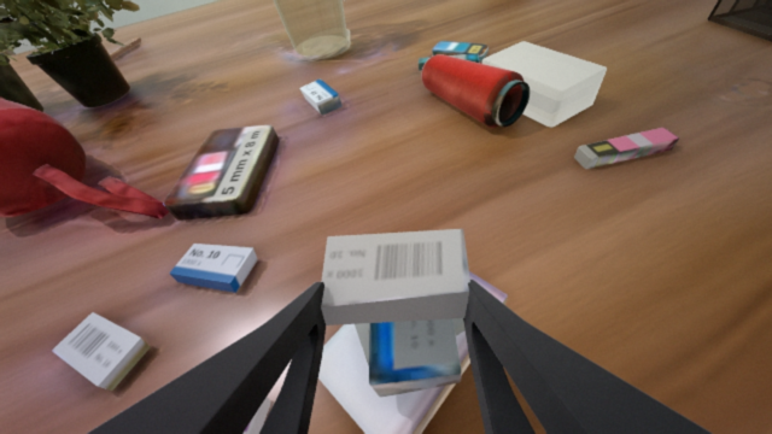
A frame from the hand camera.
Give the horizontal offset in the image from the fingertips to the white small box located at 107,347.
Left 175 millimetres.
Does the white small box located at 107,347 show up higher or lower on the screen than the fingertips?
Lower.
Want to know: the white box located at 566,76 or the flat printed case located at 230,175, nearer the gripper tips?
The flat printed case.
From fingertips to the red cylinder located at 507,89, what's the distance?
230 millimetres.
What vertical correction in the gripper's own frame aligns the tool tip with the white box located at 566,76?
Up 55 millimetres.
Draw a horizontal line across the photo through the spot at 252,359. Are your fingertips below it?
No.
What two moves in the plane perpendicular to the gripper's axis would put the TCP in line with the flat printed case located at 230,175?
Left 147 millimetres / down 23 millimetres.
